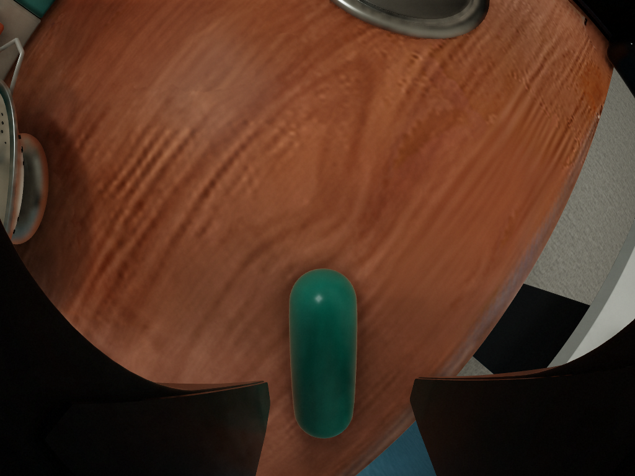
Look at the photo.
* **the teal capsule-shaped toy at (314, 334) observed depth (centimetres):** 10.0
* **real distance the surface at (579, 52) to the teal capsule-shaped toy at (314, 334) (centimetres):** 22.7
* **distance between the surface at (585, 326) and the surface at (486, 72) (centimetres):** 18.9
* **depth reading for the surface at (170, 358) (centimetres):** 12.5
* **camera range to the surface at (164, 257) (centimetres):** 12.2
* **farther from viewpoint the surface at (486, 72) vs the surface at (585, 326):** surface at (585, 326)
